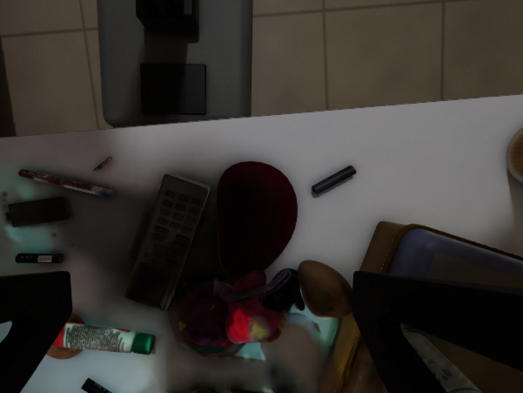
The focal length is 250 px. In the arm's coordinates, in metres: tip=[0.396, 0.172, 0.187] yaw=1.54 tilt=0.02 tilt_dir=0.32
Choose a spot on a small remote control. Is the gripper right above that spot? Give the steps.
Small remote control: at (178, 234)
Going straight down, the gripper lands at: (228, 199)
Gap right in the image ≈ -0.048 m
Gap up in the image ≈ -0.035 m
Image right, in the arm's axes = (cos(yaw), sin(yaw)) = (cos(1.54), sin(1.54)) = (0.031, 1.000)
Image up, in the arm's axes = (-sin(yaw), cos(yaw)) = (-1.000, 0.031)
Move = gap right · image right + gap up · image up = -0.048 · (0.031, 1.000) + (-0.035) · (-1.000, 0.031) = (0.034, -0.049) m
Goal = tip + move = (0.396, 0.172) + (0.034, -0.049) = (0.430, 0.123) m
Length of the move = √(0.034² + (-0.049)²) = 0.060 m
Lined up (within 0.02 m)? 0.060 ≥ 0.02, so no
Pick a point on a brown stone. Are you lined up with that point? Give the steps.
Brown stone: at (322, 279)
Going straight down, the gripper lands at: (228, 199)
Gap right in the image ≈ 0.089 m
Gap up in the image ≈ -0.074 m
Image right, in the arm's axes = (cos(yaw), sin(yaw)) = (cos(1.54), sin(1.54)) = (0.031, 1.000)
Image up, in the arm's axes = (-sin(yaw), cos(yaw)) = (-1.000, 0.031)
Move = gap right · image right + gap up · image up = 0.089 · (0.031, 1.000) + (-0.074) · (-1.000, 0.031) = (0.077, 0.087) m
Goal = tip + move = (0.396, 0.172) + (0.077, 0.087) = (0.473, 0.259) m
Length of the move = √(0.077² + 0.087²) = 0.116 m
Lined up (within 0.02 m)? 0.116 ≥ 0.02, so no
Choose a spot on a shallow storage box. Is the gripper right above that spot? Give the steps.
Shallow storage box: at (335, 362)
Going straight down, the gripper lands at: (228, 199)
Gap right in the image ≈ 0.110 m
Gap up in the image ≈ -0.172 m
Image right, in the arm's axes = (cos(yaw), sin(yaw)) = (cos(1.54), sin(1.54)) = (0.031, 1.000)
Image up, in the arm's axes = (-sin(yaw), cos(yaw)) = (-1.000, 0.031)
Move = gap right · image right + gap up · image up = 0.110 · (0.031, 1.000) + (-0.172) · (-1.000, 0.031) = (0.175, 0.105) m
Goal = tip + move = (0.396, 0.172) + (0.175, 0.105) = (0.571, 0.277) m
Length of the move = √(0.175² + 0.105²) = 0.204 m
Lined up (within 0.02 m)? 0.204 ≥ 0.02, so no
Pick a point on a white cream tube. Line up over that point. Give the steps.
White cream tube: at (78, 339)
Going straight down, the gripper lands at: (228, 199)
Gap right in the image ≈ -0.154 m
Gap up in the image ≈ -0.148 m
Image right, in the arm's axes = (cos(yaw), sin(yaw)) = (cos(1.54), sin(1.54)) = (0.031, 1.000)
Image up, in the arm's axes = (-sin(yaw), cos(yaw)) = (-1.000, 0.031)
Move = gap right · image right + gap up · image up = -0.154 · (0.031, 1.000) + (-0.148) · (-1.000, 0.031) = (0.143, -0.159) m
Goal = tip + move = (0.396, 0.172) + (0.143, -0.159) = (0.539, 0.013) m
Length of the move = √(0.143² + (-0.159)²) = 0.214 m
Lined up to begin with (within 0.02 m)? 0.214 ≥ 0.02, so no
